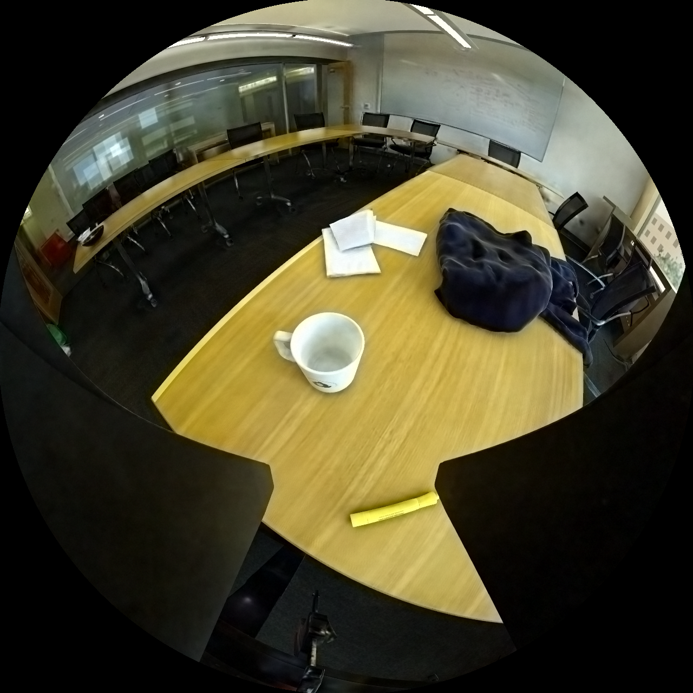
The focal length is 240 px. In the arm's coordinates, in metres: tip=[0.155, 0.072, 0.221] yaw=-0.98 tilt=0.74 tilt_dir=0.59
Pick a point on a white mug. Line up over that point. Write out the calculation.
White mug: pixel (322, 343)
Spot straight below the gripper: (347, 480)
Error right in the picture ≈ -0.040 m
Error up in the picture ≈ 0.203 m
Picture right, in the arm's axes = (cos(yaw), sin(yaw)) = (cos(-0.98), sin(-0.98)) = (0.557, -0.830)
Picture up, in the arm's axes = (-sin(yaw), cos(yaw)) = (0.830, 0.557)
Move = error right · picture right + error up · picture up = -0.040 · (0.557, -0.830) + 0.203 · (0.830, 0.557) = (0.146, 0.146) m
New position = tip + move = (0.155, 0.072) + (0.146, 0.146) = (0.301, 0.218) m
Length of the move = √(0.146² + 0.146²) = 0.206 m
Already lined up (within 0.02 m)? 0.206 ≥ 0.02, so no
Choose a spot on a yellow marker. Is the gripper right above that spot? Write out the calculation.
Yellow marker: pixel (355, 519)
Spot straight below the gripper: (347, 480)
Error right in the picture ≈ 0.009 m
Error up in the picture ≈ -0.053 m
Picture right, in the arm's axes = (cos(yaw), sin(yaw)) = (cos(-0.98), sin(-0.98)) = (0.557, -0.830)
Picture up, in the arm's axes = (-sin(yaw), cos(yaw)) = (0.830, 0.557)
Move = error right · picture right + error up · picture up = 0.009 · (0.557, -0.830) + (-0.053) · (0.830, 0.557) = (-0.039, -0.037) m
New position = tip + move = (0.155, 0.072) + (-0.039, -0.037) = (0.116, 0.035) m
Length of the move = √((-0.039)² + (-0.037)²) = 0.054 m
Lined up (within 0.02 m)? 0.054 ≥ 0.02, so no
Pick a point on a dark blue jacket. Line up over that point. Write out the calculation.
Dark blue jacket: pixel (477, 289)
Spot straight below the gripper: (347, 480)
Error right in the picture ≈ 0.250 m
Error up in the picture ≈ 0.309 m
Picture right, in the arm's axes = (cos(yaw), sin(yaw)) = (cos(-0.98), sin(-0.98)) = (0.557, -0.830)
Picture up, in the arm's axes = (-sin(yaw), cos(yaw)) = (0.830, 0.557)
Move = error right · picture right + error up · picture up = 0.250 · (0.557, -0.830) + 0.309 · (0.830, 0.557) = (0.396, -0.035) m
New position = tip + move = (0.155, 0.072) + (0.396, -0.035) = (0.551, 0.037) m
Length of the move = √(0.396² + (-0.035)²) = 0.398 m
Already lined up (within 0.02 m)? 0.398 ≥ 0.02, so no
